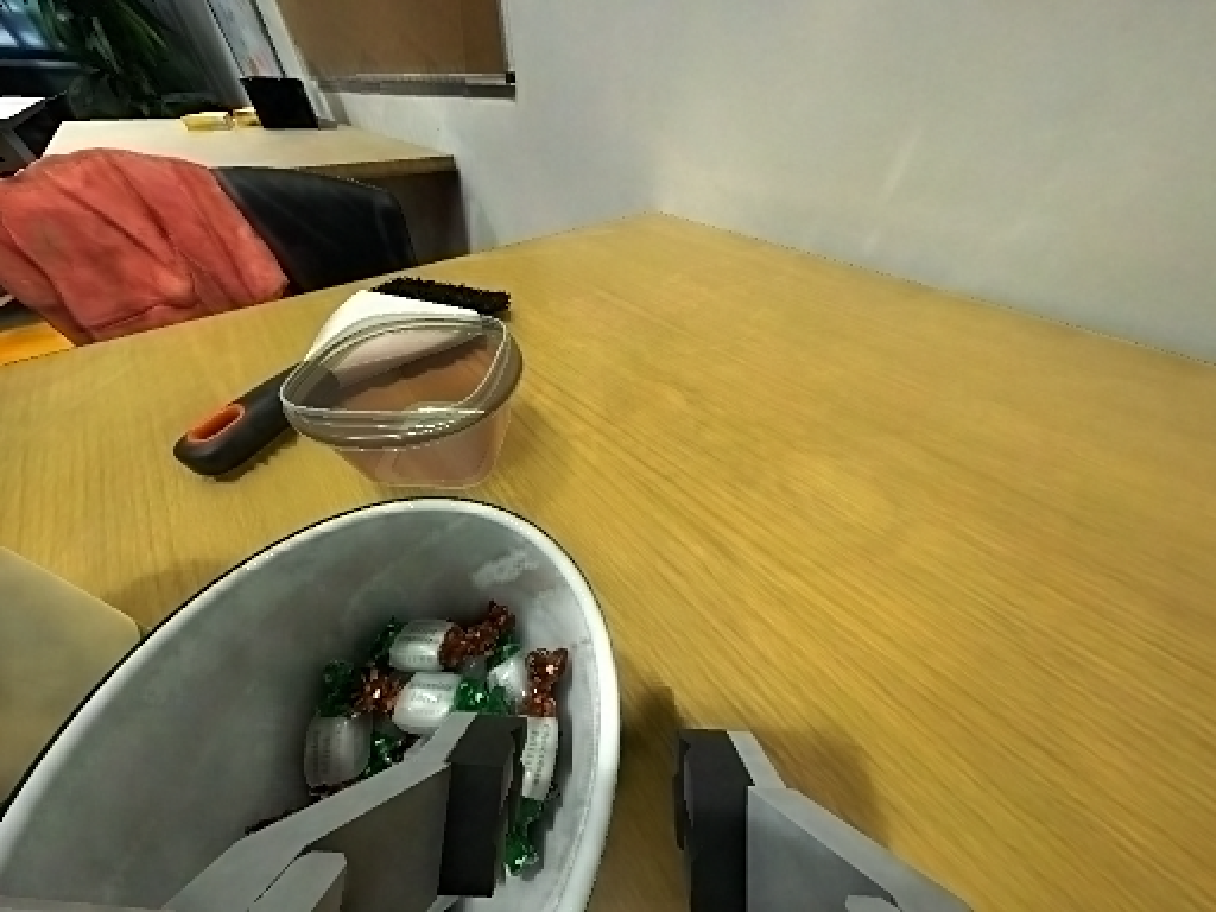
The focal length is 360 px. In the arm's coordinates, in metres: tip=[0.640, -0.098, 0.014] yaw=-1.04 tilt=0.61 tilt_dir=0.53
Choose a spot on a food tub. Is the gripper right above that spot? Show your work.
Food tub: pixel (452, 433)
Spot straight below the gripper: (599, 757)
Offset right in the image ≈ -0.082 m
Offset up in the image ≈ 0.120 m
Image right, in the arm's axes = (cos(yaw), sin(yaw)) = (cos(-1.04), sin(-1.04)) = (0.506, -0.862)
Image up, in the arm's axes = (-sin(yaw), cos(yaw)) = (0.862, 0.506)
Move = offset right × image right + offset up × image up = -0.082 × (0.506, -0.862) + 0.120 × (0.862, 0.506) = (0.062, 0.131) m
New position = tip + move = (0.640, -0.098) + (0.062, 0.131) = (0.702, 0.033) m
Length of the move = √(0.062² + 0.131²) = 0.145 m
Lined up (within 0.02 m)? 0.145 ≥ 0.02, so no
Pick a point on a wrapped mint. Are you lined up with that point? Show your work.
Wrapped mint: pixel (452, 644)
Spot straight below the gripper: (599, 757)
Offset right in the image ≈ -0.060 m
Offset up in the image ≈ 0.034 m
Image right, in the arm's axes = (cos(yaw), sin(yaw)) = (cos(-1.04), sin(-1.04)) = (0.506, -0.862)
Image up, in the arm's axes = (-sin(yaw), cos(yaw)) = (0.862, 0.506)
Move = offset right × image right + offset up × image up = -0.060 × (0.506, -0.862) + 0.034 × (0.862, 0.506) = (-0.001, 0.069) m
New position = tip + move = (0.640, -0.098) + (-0.001, 0.069) = (0.639, -0.029) m
Length of the move = √((-0.001)² + 0.069²) = 0.069 m
Lined up (within 0.02 m)? 0.069 ≥ 0.02, so no
